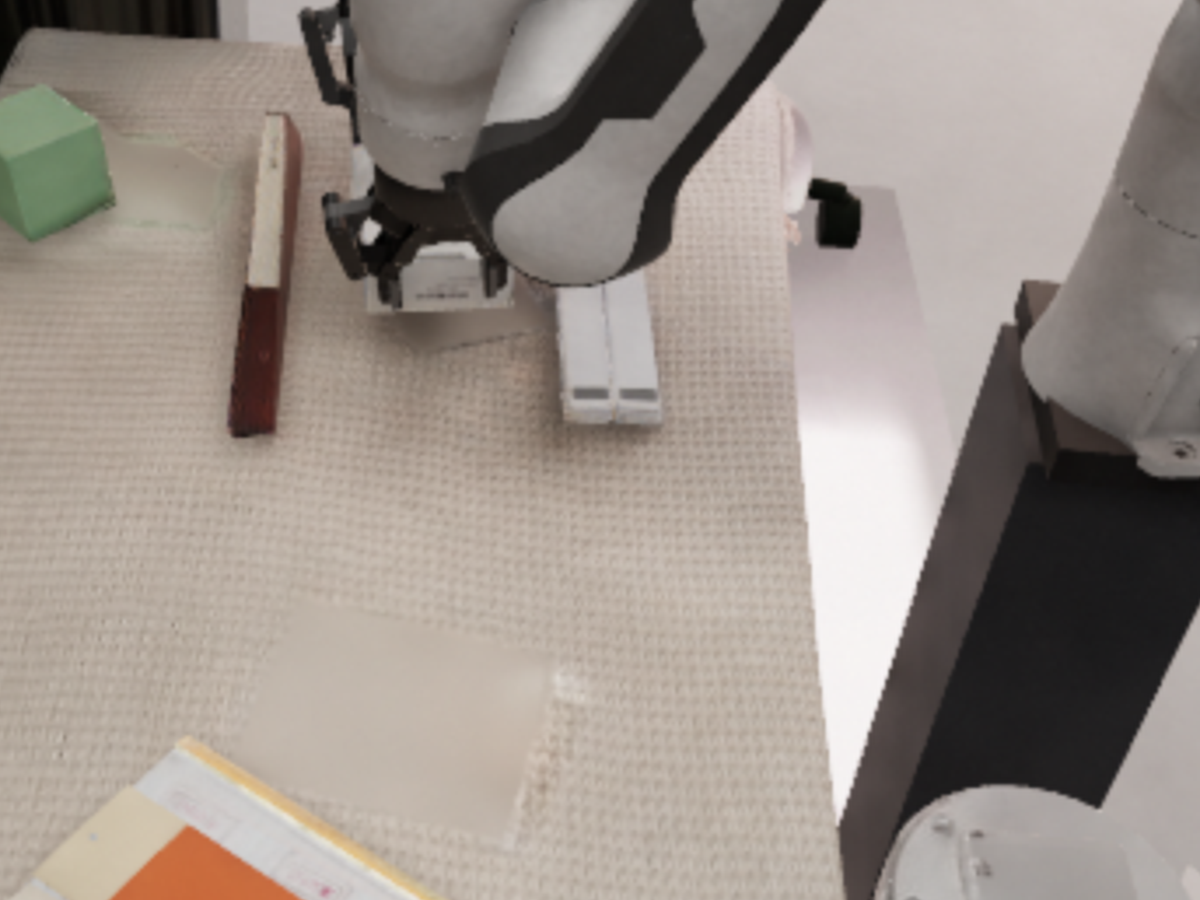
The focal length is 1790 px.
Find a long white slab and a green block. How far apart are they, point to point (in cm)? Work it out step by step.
Long white slab: at (613, 386), depth ≈ 111.0 cm
Green block: at (40, 183), depth ≈ 119.2 cm
Gap across the image ≈ 40.1 cm
Depth gap = 119.2 − 111.0 = 8.2 cm
Total distance = √(gap across the image² + depth gap²) = √(40.1² + 8.2²) = 40.9 cm
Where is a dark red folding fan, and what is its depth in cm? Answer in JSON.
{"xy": [250, 404], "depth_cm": 109.6}
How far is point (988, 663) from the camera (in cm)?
122.6
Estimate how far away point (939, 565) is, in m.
1.306
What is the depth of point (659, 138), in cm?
74.4
